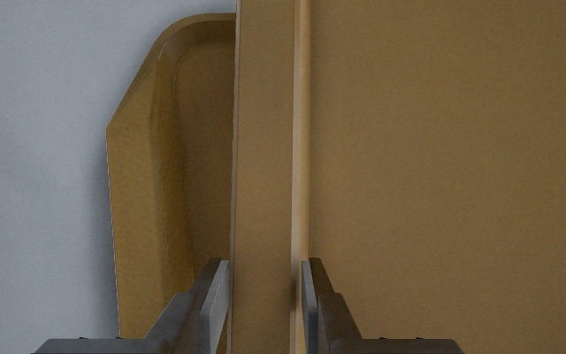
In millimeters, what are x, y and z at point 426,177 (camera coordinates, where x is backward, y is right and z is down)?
(-228, 70, 0)

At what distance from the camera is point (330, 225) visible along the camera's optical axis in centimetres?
21.7

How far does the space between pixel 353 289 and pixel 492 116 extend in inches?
4.49

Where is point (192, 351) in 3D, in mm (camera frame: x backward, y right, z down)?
(-124, -24, 47)

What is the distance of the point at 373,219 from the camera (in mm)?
221

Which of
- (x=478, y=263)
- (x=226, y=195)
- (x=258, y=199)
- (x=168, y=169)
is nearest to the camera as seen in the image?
(x=258, y=199)

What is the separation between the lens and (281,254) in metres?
0.179

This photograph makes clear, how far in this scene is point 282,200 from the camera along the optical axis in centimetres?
18.1

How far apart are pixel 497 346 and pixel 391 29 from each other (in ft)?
0.537

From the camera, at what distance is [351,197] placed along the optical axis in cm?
22.0

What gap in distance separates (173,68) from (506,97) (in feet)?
0.605

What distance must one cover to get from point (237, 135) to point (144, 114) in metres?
0.078

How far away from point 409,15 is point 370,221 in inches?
4.18

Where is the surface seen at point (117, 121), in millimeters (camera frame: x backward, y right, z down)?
(-238, -85, -28)

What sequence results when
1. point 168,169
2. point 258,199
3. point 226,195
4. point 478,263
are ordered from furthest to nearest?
point 226,195, point 168,169, point 478,263, point 258,199

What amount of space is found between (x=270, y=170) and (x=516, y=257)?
0.454ft

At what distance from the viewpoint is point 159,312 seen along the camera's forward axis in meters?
0.225

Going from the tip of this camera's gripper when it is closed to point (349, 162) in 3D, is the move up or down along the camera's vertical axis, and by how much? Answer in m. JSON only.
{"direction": "up", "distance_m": 0.048}

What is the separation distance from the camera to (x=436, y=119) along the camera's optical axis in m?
0.232

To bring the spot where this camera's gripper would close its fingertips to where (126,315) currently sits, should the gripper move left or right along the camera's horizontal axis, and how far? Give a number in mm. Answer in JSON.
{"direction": "left", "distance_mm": 69}

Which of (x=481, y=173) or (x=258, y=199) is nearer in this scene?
(x=258, y=199)

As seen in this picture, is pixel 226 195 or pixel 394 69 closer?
pixel 394 69

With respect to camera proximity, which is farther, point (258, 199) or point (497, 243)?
point (497, 243)

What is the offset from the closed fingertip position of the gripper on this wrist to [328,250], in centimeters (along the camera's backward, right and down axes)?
(-3.1, 2.8, -0.7)

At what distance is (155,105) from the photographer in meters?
0.244

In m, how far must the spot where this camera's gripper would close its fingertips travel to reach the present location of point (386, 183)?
0.079

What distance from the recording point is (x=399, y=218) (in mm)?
223
